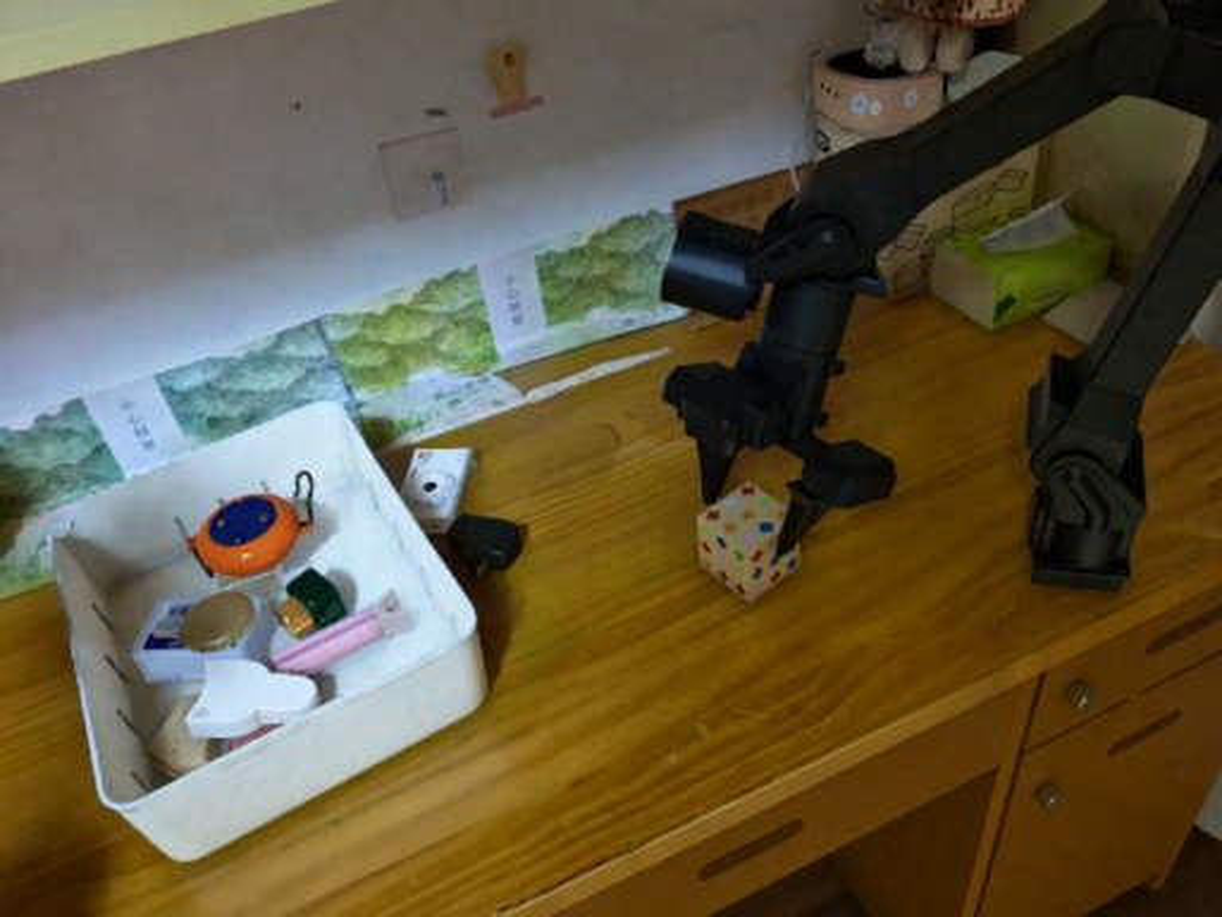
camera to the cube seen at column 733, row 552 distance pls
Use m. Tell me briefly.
The depth is 0.764 metres.
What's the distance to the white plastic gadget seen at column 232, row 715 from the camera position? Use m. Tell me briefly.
Depth: 0.704 metres.
